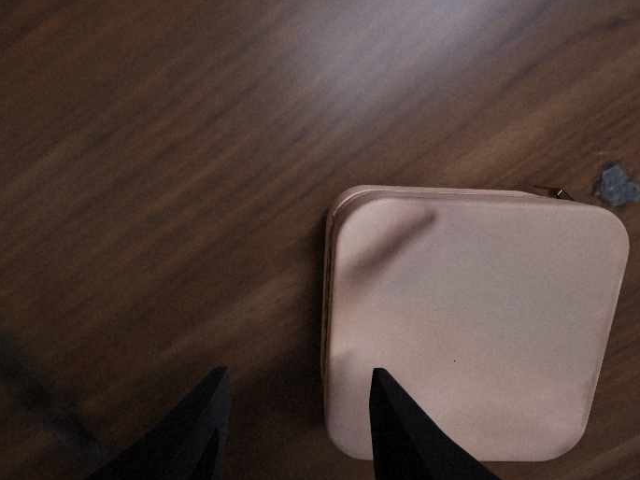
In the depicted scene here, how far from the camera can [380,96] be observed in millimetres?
164

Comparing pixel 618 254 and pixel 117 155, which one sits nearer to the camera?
pixel 618 254

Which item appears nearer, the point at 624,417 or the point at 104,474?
the point at 104,474

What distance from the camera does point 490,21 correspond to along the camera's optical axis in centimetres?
15.8

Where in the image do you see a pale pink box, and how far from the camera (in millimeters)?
[504,293], 131 millimeters

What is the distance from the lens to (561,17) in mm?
159

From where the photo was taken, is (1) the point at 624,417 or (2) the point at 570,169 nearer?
(2) the point at 570,169

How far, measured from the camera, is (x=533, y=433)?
0.474 feet

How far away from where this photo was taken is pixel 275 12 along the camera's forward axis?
156mm

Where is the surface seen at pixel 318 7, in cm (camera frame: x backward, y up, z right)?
(-15.6, 8.8, -0.1)

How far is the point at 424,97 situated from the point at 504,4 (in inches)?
1.75

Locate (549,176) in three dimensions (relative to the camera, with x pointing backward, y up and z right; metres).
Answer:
(-0.173, 0.027, 0.099)

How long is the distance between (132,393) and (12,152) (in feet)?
0.381

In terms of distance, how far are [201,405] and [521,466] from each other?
0.199 metres

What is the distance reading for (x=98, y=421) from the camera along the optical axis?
19.4 centimetres

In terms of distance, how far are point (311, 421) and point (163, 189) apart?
0.129 metres

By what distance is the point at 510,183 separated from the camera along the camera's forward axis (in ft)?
0.567

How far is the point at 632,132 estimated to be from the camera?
0.555 ft
